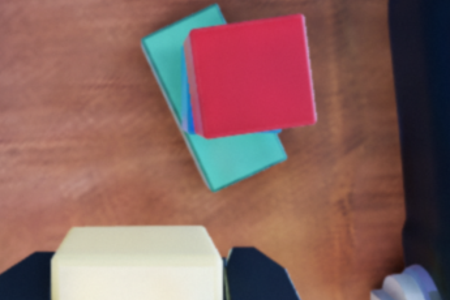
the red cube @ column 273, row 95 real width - 3.4 centimetres.
